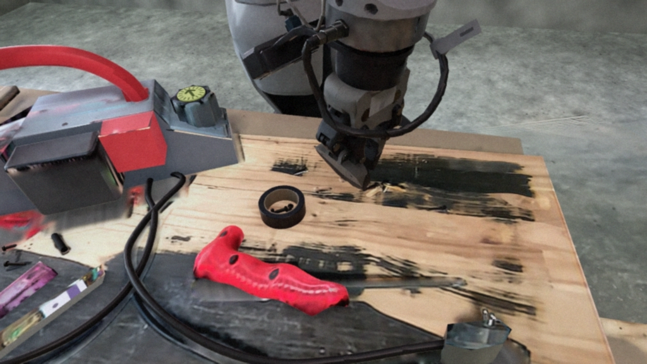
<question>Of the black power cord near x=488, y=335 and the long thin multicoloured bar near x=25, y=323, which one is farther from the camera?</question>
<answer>the long thin multicoloured bar</answer>
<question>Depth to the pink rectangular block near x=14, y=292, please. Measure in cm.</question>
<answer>34.1 cm</answer>
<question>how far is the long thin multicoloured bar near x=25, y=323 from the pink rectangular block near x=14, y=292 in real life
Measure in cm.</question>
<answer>3.8 cm</answer>
